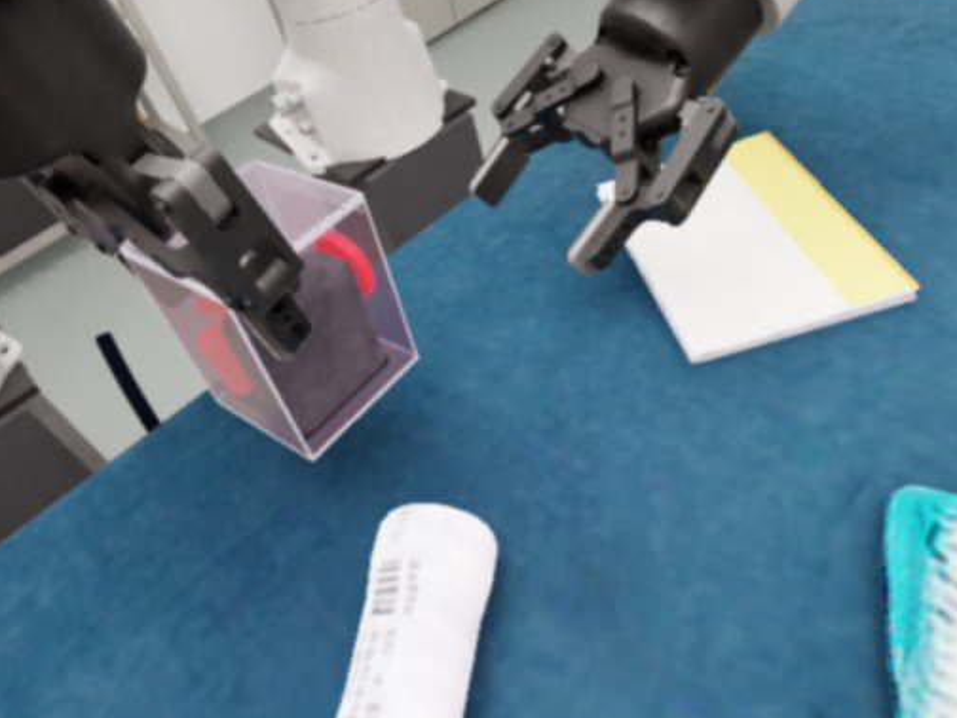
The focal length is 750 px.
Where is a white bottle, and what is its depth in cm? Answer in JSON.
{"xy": [382, 705], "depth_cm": 31.7}
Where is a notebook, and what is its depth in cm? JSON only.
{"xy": [749, 245], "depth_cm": 53.4}
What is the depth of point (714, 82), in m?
0.390
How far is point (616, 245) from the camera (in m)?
0.384
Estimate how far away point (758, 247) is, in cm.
53.1
